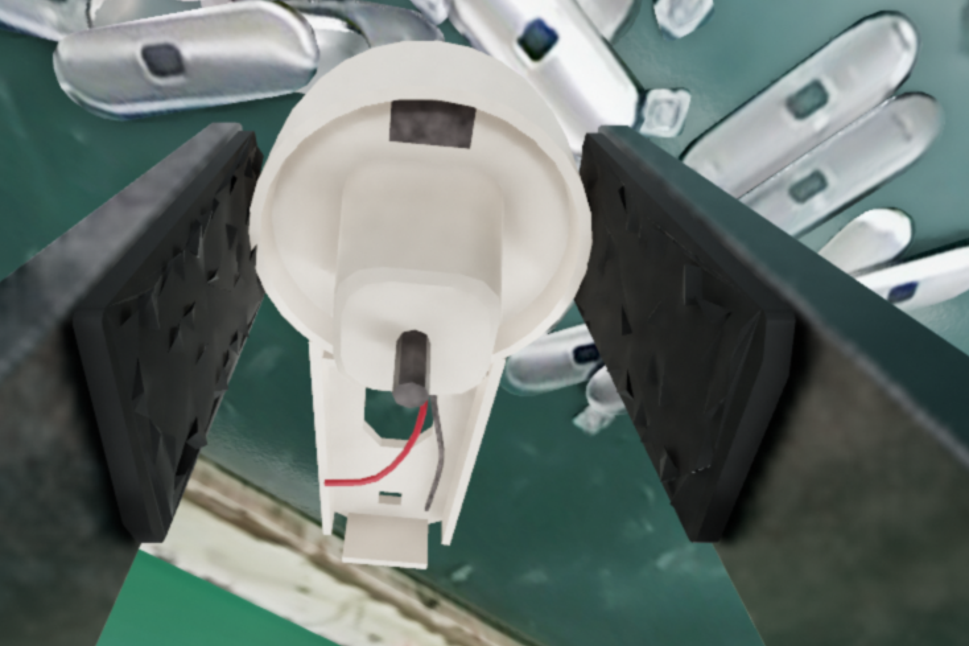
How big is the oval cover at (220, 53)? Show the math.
True size ≈ 5.3 cm
Endpoints: (58, 81), (316, 38)
Size in the image = sqrt((316 - 58)^2 + (81 - 38)^2) = 262 px
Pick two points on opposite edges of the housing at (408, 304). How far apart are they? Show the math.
True size ≈ 4.1 cm
Endpoints: (249, 224), (509, 355)
Size in the image = sqrt((509 - 249)^2 + (355 - 224)^2) = 291 px
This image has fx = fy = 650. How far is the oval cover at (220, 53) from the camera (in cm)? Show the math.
Depth = focal length * true size / size in the image = 650 * 5.3 / 262 = 13.1 cm
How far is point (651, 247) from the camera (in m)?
0.062
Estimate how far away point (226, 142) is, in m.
0.080
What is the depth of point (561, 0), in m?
0.125
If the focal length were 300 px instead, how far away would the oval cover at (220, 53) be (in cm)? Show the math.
Depth = focal length * true size / size in the image = 300 * 5.3 / 262 = 6.1 cm
